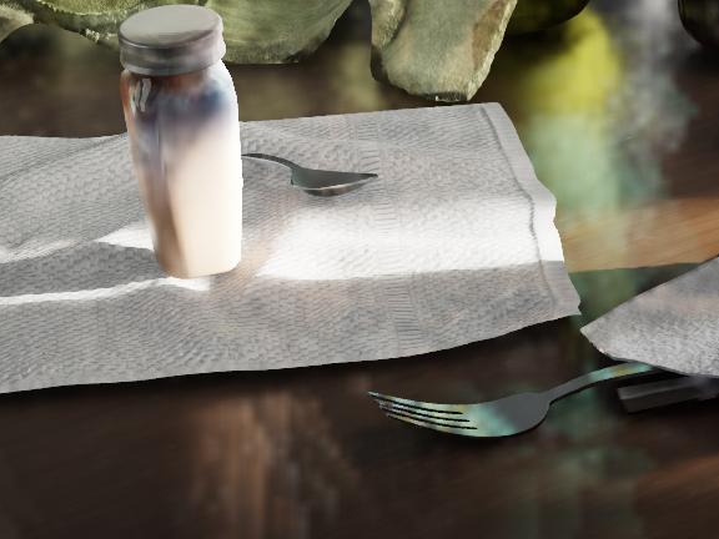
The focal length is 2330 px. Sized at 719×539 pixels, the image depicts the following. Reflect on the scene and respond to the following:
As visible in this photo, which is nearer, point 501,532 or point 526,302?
point 501,532

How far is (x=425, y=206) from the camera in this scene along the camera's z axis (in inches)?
39.54

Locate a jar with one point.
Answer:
(187, 231)

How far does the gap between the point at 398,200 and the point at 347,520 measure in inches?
10.69

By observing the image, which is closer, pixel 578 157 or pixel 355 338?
pixel 355 338

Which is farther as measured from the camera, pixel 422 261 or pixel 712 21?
pixel 712 21

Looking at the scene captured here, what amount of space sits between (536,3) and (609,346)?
407 millimetres

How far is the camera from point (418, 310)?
0.910 metres

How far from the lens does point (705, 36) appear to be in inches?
46.46

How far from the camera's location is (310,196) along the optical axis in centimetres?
103.2

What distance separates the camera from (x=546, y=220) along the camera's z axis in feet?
3.242

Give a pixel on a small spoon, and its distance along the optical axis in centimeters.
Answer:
(315, 182), 104.0 centimeters

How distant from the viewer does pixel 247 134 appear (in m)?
1.075

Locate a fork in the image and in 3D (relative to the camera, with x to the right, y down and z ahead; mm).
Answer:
(492, 426), at (47, 55, 816)

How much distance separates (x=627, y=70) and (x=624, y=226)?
212 mm

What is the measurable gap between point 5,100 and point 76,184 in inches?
6.61

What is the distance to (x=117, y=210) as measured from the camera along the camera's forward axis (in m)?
1.034

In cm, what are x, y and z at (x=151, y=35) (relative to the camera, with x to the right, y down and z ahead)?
(-8.1, -9.1, 90.6)

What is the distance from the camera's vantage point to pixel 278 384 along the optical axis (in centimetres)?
86.6

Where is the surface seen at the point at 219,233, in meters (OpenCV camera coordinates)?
(-0.057, -0.014, 0.943)
